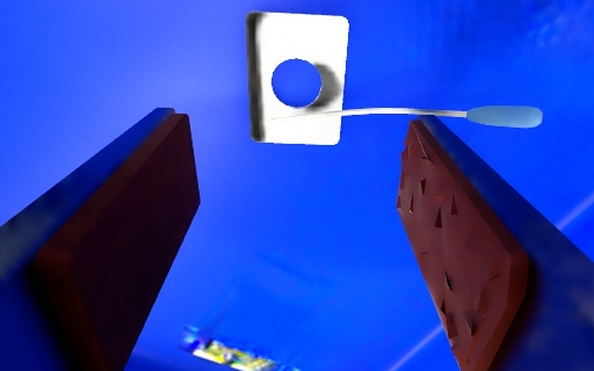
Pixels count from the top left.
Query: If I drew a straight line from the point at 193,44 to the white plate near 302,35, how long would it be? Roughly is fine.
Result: Around 3cm
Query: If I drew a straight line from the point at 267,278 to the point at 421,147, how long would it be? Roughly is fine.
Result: Around 11cm
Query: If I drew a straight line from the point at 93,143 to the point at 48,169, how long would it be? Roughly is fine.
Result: Around 2cm
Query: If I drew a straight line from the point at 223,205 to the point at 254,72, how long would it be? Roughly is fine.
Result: Around 5cm
